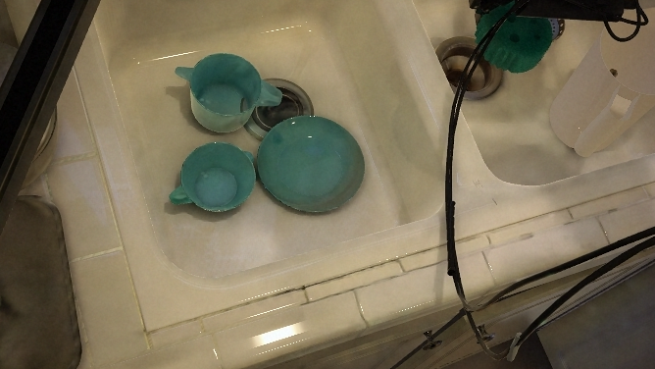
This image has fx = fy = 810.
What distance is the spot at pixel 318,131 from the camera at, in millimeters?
The distance between the lens and the spot at pixel 318,131 is 1163 millimetres.

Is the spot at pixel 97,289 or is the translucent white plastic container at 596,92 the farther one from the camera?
Of the pair the spot at pixel 97,289 and the translucent white plastic container at 596,92, the one farther out is the translucent white plastic container at 596,92.

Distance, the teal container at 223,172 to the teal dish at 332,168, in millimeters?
The teal dish at 332,168 lies at a distance from the teal container at 223,172 of about 153 millimetres.

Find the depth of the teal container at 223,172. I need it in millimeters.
The distance from the camera to the teal container at 223,172 is 1115 millimetres.

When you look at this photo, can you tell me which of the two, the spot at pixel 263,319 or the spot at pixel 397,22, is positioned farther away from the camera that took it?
In this photo, of the spot at pixel 263,319 and the spot at pixel 397,22, the more distant one is the spot at pixel 397,22.

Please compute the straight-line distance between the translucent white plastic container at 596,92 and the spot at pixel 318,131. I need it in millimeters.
In the real scene, the translucent white plastic container at 596,92 and the spot at pixel 318,131 are separated by 387 millimetres, point to point.

